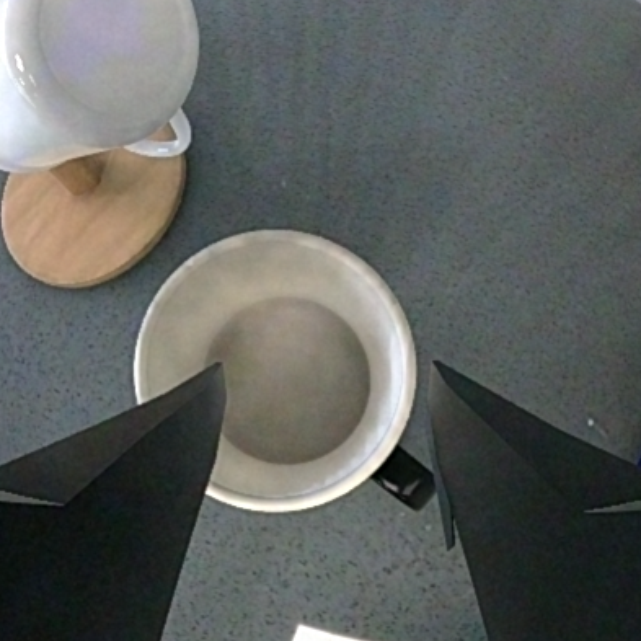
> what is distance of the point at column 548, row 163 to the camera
About 0.265 m.
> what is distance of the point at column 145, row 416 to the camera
About 0.069 m.
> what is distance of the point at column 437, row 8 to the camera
About 0.290 m.
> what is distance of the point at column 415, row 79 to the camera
About 0.275 m.
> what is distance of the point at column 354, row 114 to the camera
About 0.269 m.
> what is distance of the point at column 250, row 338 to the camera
About 0.237 m.
